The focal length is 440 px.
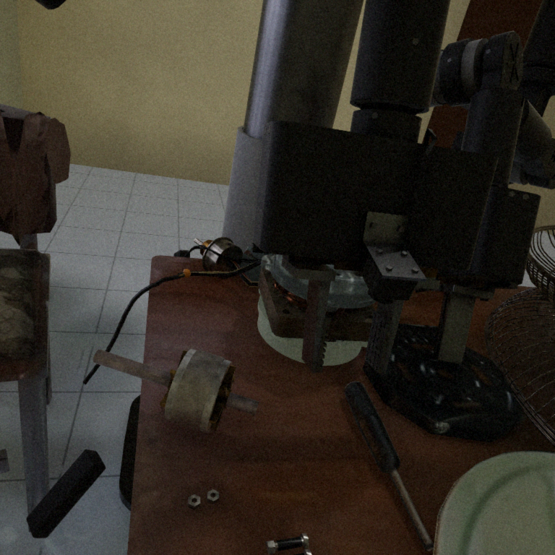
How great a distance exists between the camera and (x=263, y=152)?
0.267 meters

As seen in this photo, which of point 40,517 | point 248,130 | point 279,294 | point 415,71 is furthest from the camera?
point 248,130

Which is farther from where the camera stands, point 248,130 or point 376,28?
point 248,130

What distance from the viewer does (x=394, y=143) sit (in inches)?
10.06

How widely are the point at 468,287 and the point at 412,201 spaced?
0.170 metres

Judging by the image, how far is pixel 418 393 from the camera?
379mm

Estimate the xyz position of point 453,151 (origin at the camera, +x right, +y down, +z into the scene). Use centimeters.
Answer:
(10.5, -7.5, 26.5)

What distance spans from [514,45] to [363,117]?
27.2 cm

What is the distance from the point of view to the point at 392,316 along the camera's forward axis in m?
0.297

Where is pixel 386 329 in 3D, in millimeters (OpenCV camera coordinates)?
(73, 35, 299)

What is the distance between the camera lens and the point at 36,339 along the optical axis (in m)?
0.776

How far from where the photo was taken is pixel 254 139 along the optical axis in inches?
29.50

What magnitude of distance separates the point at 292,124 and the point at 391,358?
0.846 feet

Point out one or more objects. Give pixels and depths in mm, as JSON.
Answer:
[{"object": "motor rotor", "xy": [191, 408], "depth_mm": 286}, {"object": "black screwdriver", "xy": [360, 408], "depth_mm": 343}, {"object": "metal fan guard", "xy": [488, 347], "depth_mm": 472}]

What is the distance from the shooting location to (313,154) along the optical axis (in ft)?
0.809

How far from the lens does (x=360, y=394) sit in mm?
354

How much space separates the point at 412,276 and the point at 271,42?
0.587 metres

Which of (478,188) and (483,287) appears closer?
(478,188)
